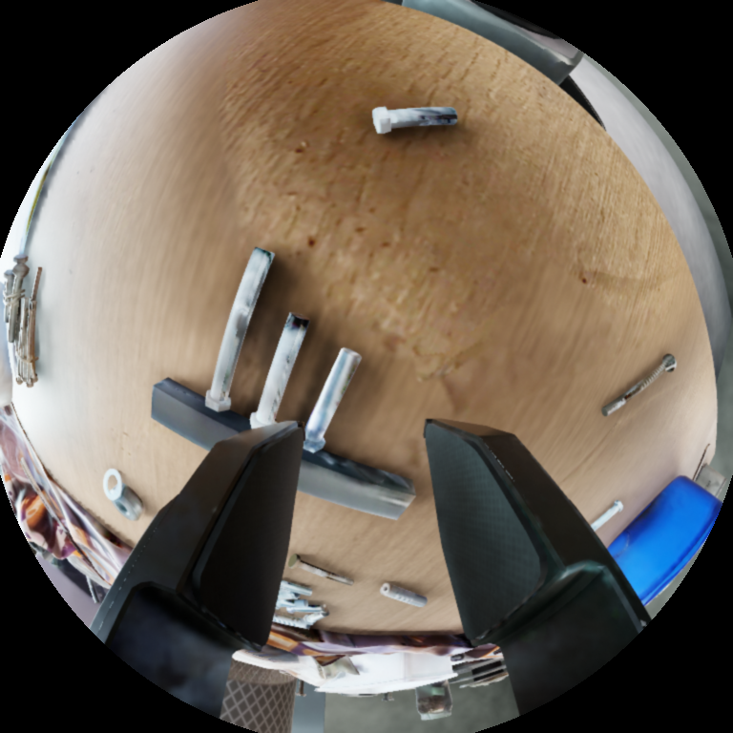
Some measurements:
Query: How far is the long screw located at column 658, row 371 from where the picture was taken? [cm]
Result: 9.3 cm
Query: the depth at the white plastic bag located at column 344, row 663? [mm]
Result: 186 mm
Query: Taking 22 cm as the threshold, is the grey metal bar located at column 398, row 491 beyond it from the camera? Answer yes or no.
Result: no
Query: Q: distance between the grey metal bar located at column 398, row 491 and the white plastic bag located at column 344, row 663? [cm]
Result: 35.8 cm
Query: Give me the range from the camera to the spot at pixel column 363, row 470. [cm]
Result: 10.2 cm
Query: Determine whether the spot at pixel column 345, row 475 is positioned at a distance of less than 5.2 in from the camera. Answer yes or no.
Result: yes
